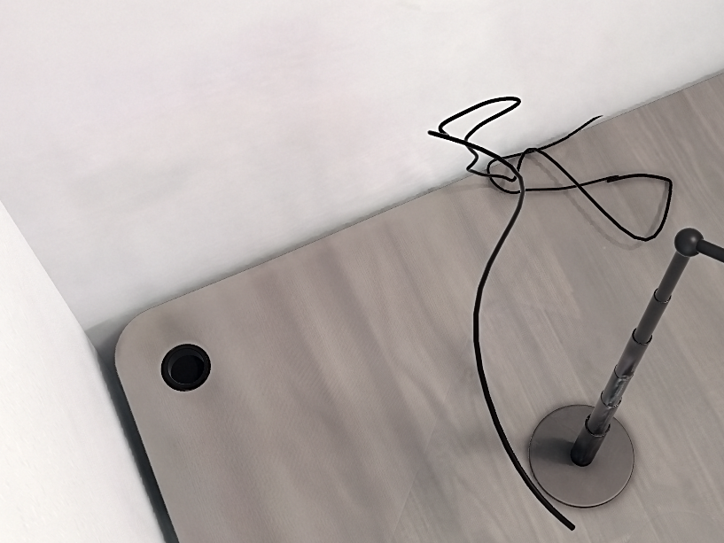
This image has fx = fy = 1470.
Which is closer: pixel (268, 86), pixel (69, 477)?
pixel (69, 477)

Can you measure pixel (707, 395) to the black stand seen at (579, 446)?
about 0.20 metres

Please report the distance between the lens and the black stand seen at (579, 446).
about 1.63 metres

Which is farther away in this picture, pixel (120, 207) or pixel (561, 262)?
pixel (561, 262)

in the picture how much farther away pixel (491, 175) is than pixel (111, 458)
about 0.28 metres

